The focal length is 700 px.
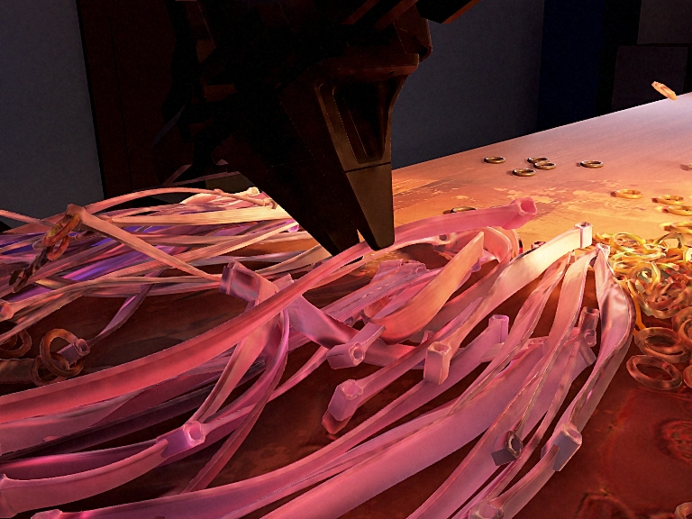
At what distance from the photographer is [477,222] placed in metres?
0.333

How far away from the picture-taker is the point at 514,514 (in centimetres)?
27.9

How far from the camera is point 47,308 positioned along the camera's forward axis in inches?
16.62

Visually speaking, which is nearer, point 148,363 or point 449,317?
point 148,363

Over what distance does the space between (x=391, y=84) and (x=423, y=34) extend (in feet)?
0.185

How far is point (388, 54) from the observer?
0.910 feet

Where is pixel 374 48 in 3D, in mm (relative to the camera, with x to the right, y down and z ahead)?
(11, -83, 273)

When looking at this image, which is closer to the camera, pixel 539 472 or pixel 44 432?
pixel 539 472

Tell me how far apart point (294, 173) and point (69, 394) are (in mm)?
135

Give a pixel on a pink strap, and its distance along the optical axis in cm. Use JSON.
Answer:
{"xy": [154, 370], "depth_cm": 22.9}

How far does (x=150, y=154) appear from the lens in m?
0.349

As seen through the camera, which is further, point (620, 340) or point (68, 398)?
point (620, 340)

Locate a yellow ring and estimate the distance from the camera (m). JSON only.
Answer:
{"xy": [616, 245], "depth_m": 0.573}

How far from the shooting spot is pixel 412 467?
0.290 metres

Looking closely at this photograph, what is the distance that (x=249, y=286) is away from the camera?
43.9cm

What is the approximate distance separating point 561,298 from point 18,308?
33.6 cm

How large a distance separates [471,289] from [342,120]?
16.4cm

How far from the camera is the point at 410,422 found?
1.061ft

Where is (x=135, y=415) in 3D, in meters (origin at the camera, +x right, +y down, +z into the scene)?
(-0.099, 0.074, 0.329)
